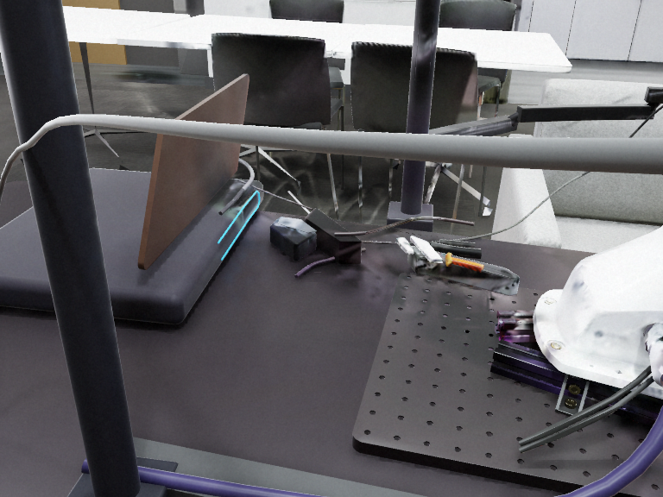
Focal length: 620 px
What distance separates the power brick near (301,235) from the camera? In cm, please. Round it.
=> 84
At what distance from the camera does pixel (521,362) appear? In cm, please. Round it.
=> 58
what depth is the black box near (336,245) at
In cm, please. Round it.
=> 82
What's the spatial distance between the black box near (336,245) and the power brick near (301,235)? In cm, please. Round it.
=> 5
What's the distance from my viewpoint to pixel (227,294)? In cm, please. Round it.
=> 75
What depth does the camera see pixel (619,458) at? In cm, please. Round it.
=> 51
how far pixel (619,458) from pixel (227,294)
In cm, please. Round it.
=> 45
Where along the depth axis is pixel (137,364), counting from the camera? In cm, please. Round it.
=> 62
